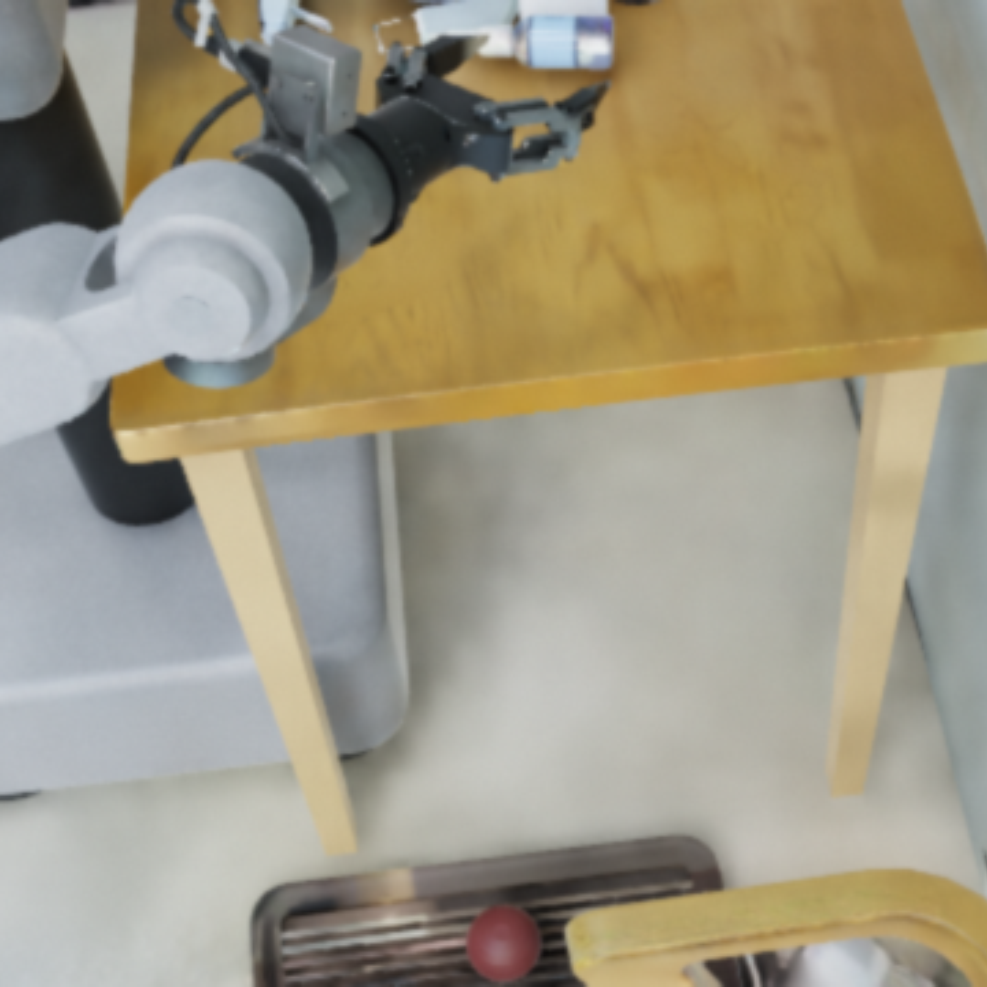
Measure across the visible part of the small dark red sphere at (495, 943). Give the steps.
Physical span ≈ 7.0 cm
Edges: (466, 943), (540, 943)
Span in the image = 540 - 466 = 74 px
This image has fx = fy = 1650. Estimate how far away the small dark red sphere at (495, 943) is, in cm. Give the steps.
Distance = focal length · physical span / span in the image = 1650 · 7.0 / 74 = 156.1 cm
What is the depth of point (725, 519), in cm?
189.1
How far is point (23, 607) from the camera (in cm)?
157.9
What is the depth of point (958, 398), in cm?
154.3
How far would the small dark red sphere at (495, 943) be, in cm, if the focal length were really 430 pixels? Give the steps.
Distance = focal length · physical span / span in the image = 430 · 7.0 / 74 = 40.7 cm
